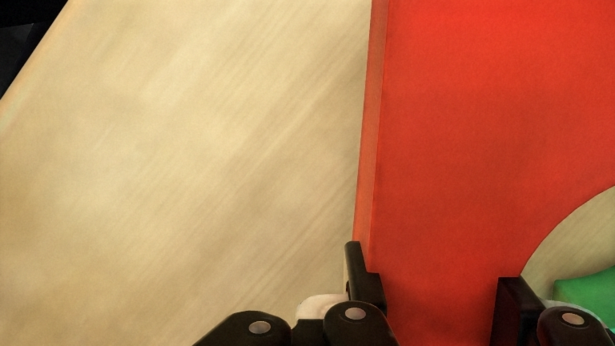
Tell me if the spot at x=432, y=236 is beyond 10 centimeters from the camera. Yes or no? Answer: yes
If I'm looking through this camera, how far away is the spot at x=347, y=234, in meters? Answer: 0.236 meters
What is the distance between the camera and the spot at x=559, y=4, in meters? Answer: 0.125 meters
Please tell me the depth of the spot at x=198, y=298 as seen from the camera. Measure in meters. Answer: 0.246 meters
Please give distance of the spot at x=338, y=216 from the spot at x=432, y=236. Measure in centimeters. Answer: 9.7 centimeters
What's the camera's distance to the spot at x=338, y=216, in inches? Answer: 9.2 inches
